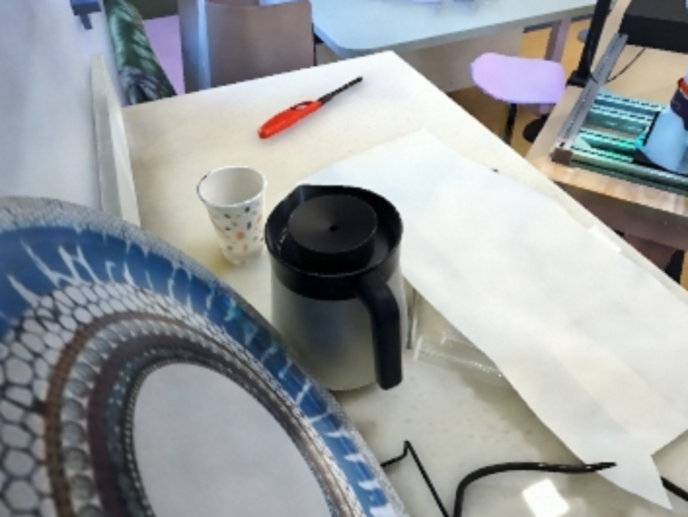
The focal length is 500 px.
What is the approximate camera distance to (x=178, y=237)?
0.75m

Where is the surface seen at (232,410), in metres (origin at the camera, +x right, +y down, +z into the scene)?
(-0.075, 0.102, 0.341)

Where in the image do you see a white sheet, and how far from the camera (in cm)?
(583,317), 59.8 cm

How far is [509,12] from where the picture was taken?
1836 millimetres

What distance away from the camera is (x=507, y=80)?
5.589 feet

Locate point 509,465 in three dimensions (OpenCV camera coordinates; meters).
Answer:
(0.149, 0.186, 0.455)

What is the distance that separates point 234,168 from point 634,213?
2.744 feet

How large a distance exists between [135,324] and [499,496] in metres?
0.36

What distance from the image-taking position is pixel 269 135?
927 millimetres

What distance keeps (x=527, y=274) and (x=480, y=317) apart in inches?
4.39

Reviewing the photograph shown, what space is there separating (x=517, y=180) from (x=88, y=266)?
67.1 cm

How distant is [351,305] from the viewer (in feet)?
1.52

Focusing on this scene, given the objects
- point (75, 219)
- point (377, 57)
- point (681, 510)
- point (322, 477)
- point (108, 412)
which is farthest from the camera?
point (377, 57)

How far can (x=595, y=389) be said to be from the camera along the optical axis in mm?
514

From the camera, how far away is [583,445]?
47.3 cm

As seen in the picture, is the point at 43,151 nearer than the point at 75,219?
No

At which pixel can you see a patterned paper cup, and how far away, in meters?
(221, 194), 0.686 meters

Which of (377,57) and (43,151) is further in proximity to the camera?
(377,57)

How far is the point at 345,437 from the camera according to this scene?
480mm
